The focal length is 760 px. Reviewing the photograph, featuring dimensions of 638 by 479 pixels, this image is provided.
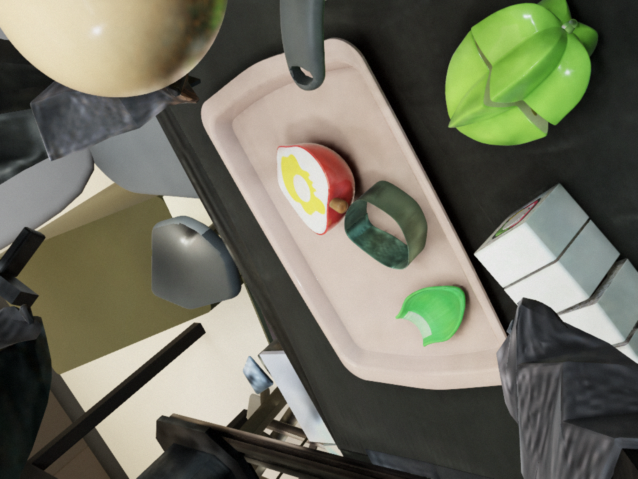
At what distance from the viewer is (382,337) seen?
503mm

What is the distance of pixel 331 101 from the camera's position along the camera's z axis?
16.32 inches

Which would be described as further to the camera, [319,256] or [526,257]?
[319,256]

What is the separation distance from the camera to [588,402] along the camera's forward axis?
7.4cm

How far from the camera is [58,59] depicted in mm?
119

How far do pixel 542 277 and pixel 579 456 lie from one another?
27.7 cm

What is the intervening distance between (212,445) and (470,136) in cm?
49.8

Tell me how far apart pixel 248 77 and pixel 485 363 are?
214mm

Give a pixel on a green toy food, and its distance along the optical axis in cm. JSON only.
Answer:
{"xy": [547, 40], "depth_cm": 27.8}

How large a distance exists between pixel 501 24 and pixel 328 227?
0.549 feet

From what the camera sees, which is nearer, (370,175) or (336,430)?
(370,175)

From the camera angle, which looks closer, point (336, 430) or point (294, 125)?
point (294, 125)

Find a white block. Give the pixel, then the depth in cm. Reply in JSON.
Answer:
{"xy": [538, 221], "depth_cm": 33.3}

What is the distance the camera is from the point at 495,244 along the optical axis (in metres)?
0.346

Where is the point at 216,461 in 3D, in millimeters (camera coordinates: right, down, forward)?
(-101, 217, 743)

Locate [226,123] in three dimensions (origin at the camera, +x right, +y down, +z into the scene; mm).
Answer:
(-59, -74, 479)

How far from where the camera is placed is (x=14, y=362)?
0.088 metres

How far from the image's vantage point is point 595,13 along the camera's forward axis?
29.9cm

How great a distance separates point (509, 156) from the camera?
36.2 cm
